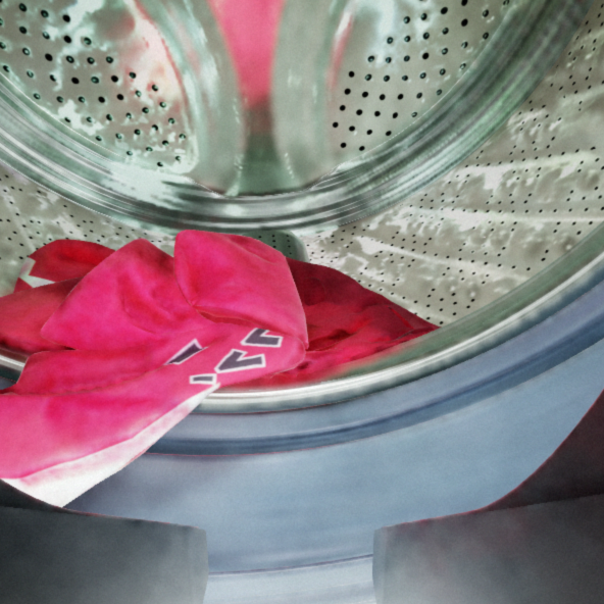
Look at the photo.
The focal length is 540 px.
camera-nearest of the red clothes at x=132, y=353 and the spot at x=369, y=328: red clothes at x=132, y=353
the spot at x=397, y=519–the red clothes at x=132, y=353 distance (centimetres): 10.5
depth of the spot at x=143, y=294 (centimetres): 17.5
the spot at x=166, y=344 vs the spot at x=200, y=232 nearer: spot at x=166, y=344
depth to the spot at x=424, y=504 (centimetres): 18.3
